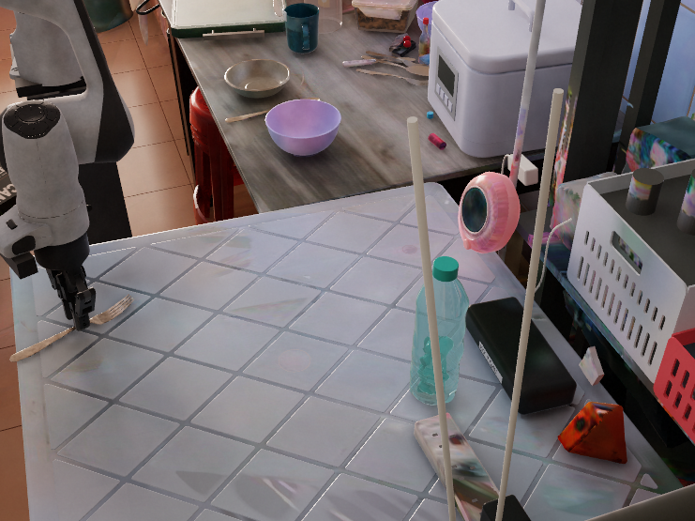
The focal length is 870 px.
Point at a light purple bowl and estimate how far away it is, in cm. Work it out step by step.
Location: (312, 131)
Edges: (267, 128), (338, 128)
Apparent size = 338 - 267 = 71 px
Actual size: about 13.7 cm
Distance from the camera = focal length * actual size / apparent size = 870 * 13.7 / 71 = 167.9 cm
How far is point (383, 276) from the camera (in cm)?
142.9
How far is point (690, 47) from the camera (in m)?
1.631
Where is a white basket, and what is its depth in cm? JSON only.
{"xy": [625, 248], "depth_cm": 115.2}
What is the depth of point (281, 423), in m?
1.177
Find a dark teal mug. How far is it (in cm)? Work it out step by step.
Location: (304, 40)
Edges: (300, 3), (300, 53)
Apparent size = 53 - 3 = 50 px
Actual size: about 12.0 cm
Distance from the camera = focal length * actual size / apparent size = 870 * 12.0 / 50 = 208.8 cm
